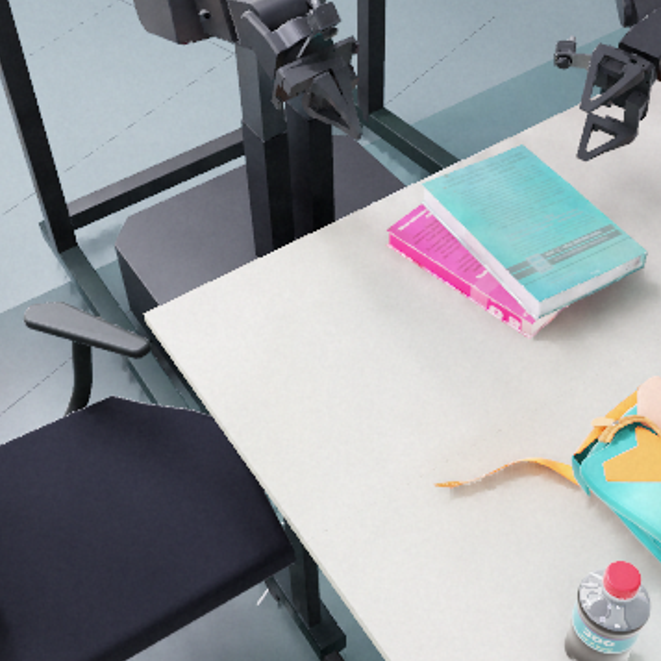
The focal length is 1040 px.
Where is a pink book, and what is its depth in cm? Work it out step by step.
Pixel: (413, 243)
Opposite edges: (399, 220), (544, 327)
Apparent size = sqrt((544 - 399)^2 + (327 - 220)^2) = 180 px
Actual size ≈ 23.9 cm
Distance = focal length * actual size / apparent size = 1040 * 23.9 / 180 = 138.1 cm
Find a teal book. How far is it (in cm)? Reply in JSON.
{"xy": [478, 200], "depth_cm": 136.1}
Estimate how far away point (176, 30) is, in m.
1.365
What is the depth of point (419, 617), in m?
1.051
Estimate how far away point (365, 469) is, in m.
1.174
